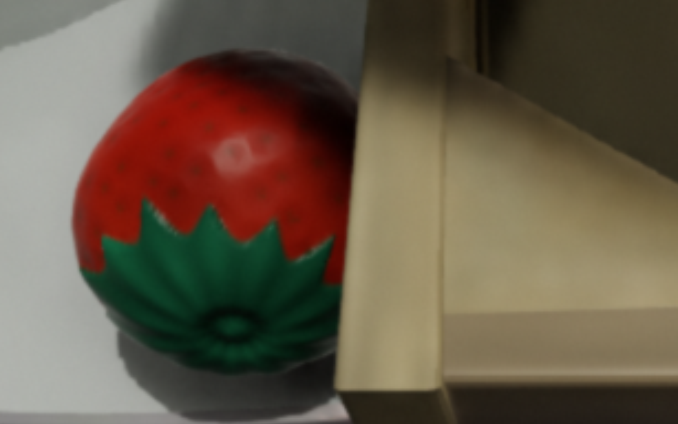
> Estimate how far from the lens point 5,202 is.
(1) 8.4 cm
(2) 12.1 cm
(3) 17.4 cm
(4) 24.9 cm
(3) 17.4 cm
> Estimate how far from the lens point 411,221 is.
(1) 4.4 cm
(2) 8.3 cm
(2) 8.3 cm
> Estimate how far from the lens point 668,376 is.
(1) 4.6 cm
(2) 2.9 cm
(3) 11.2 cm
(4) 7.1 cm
(4) 7.1 cm
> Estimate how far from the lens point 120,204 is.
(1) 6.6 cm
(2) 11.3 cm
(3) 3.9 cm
(2) 11.3 cm
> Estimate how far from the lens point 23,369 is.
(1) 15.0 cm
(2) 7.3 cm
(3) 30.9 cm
(1) 15.0 cm
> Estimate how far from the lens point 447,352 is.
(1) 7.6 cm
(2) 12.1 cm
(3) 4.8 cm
(1) 7.6 cm
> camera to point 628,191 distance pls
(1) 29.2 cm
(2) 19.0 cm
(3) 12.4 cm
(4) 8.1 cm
(4) 8.1 cm
